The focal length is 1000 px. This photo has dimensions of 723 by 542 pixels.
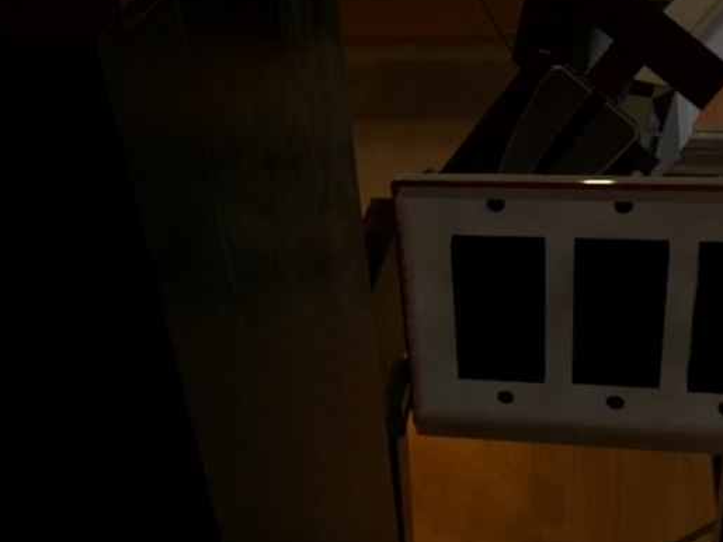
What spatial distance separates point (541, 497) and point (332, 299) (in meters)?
1.205

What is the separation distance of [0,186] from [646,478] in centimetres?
162.5

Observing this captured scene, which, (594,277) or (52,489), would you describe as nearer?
(594,277)

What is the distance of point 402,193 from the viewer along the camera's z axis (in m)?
0.367

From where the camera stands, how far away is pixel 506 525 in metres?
1.810

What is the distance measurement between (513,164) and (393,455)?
80.5 centimetres

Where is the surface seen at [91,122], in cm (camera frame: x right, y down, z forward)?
(-11.5, -6.3, 42.8)

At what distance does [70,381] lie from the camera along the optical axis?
531mm

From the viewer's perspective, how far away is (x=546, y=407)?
0.427m

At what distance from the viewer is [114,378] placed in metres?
0.522

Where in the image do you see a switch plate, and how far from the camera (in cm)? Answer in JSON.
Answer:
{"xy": [579, 353], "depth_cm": 39.7}

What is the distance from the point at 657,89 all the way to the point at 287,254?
260mm

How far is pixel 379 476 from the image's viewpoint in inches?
38.54

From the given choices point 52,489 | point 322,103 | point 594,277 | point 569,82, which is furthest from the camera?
point 322,103

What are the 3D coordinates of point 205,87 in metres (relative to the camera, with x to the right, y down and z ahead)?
(-0.080, -0.095, 0.516)

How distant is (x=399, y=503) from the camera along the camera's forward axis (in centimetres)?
125.6

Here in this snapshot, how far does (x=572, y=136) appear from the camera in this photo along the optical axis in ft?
1.552
